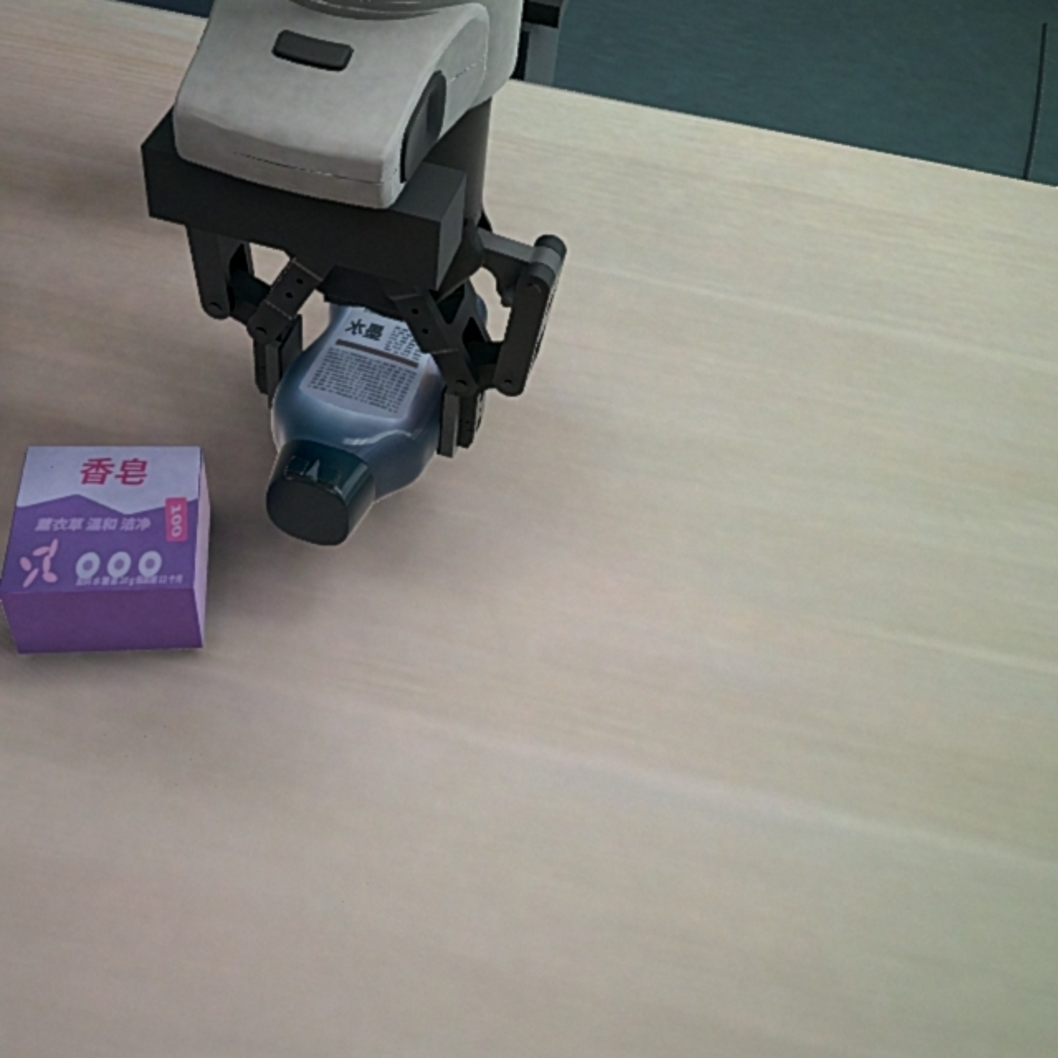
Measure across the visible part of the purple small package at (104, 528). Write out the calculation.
Actual span ≈ 7.9 cm
Opposite edges: (104, 446), (104, 650)
Span in the image = 650 − 446 = 204 px
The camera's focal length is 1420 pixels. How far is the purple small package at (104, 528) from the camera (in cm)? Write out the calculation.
Distance = focal length × actual span ÷ span in the image = 1420 × 7.9 ÷ 204 = 55.0 cm
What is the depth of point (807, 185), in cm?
77.2
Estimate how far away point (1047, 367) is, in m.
0.695
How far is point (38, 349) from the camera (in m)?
0.630
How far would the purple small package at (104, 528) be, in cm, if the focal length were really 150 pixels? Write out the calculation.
Distance = focal length × actual span ÷ span in the image = 150 × 7.9 ÷ 204 = 5.8 cm
